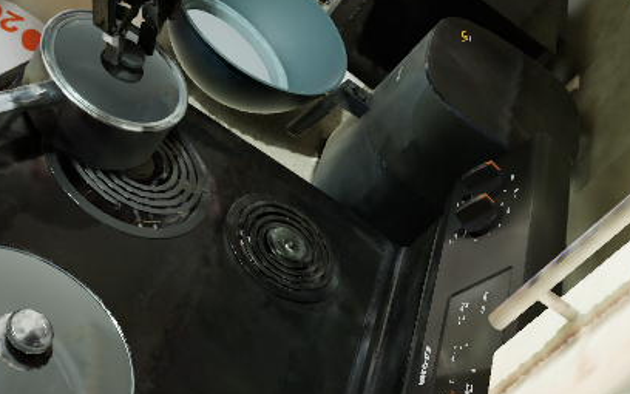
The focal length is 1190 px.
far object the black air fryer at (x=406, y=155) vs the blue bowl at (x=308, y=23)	the blue bowl
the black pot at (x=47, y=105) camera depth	1.38 meters
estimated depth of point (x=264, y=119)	1.84 meters
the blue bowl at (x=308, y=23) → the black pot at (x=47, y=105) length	0.62 meters
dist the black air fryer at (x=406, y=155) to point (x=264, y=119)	0.29 meters
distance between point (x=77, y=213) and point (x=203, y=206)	0.19 meters
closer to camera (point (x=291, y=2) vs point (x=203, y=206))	point (x=203, y=206)
